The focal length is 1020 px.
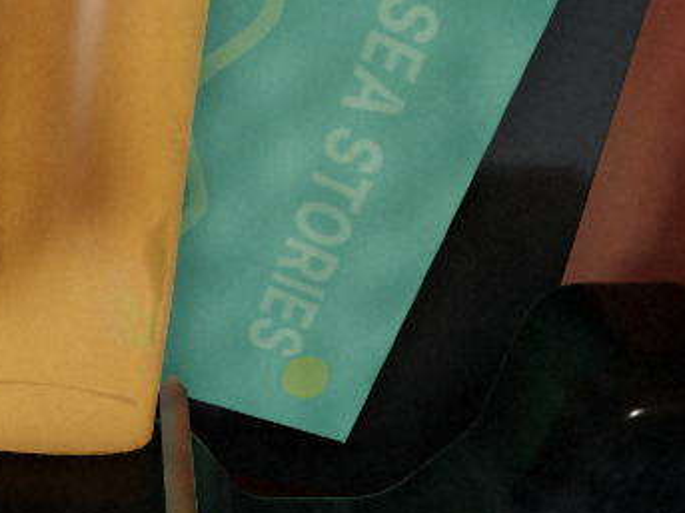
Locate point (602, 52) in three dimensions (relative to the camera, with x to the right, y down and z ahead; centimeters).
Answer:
(5.7, -4.5, 24.0)

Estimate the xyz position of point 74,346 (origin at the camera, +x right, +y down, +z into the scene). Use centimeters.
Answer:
(-5.0, 1.7, 18.6)

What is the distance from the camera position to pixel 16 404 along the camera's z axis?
188 millimetres

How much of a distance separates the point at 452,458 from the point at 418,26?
0.300 ft

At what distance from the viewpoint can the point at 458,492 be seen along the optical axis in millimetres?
217

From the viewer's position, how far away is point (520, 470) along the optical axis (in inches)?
8.00

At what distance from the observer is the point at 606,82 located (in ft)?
0.80

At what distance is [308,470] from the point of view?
0.26 metres

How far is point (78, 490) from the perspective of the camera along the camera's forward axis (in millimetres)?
187

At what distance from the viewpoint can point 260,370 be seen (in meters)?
0.23

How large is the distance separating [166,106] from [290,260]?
0.06 m

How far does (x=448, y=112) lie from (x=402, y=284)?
0.125 ft

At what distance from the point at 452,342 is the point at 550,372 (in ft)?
0.19

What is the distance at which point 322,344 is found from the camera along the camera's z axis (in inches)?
9.02

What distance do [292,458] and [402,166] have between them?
85 mm

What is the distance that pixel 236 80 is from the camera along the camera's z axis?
0.21 m

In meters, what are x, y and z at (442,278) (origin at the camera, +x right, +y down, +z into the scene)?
(0.024, 0.006, 0.251)
